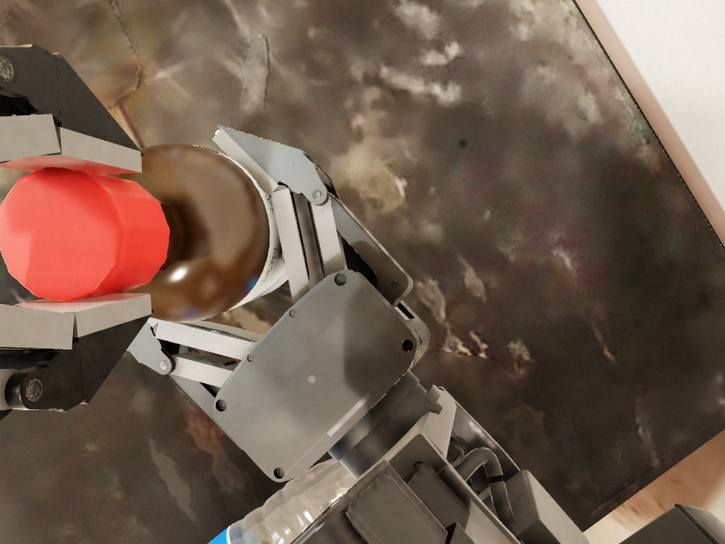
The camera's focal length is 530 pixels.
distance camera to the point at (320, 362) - 19.4 centimetres
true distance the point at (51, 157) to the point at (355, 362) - 11.5 centimetres
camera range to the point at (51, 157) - 12.1 centimetres
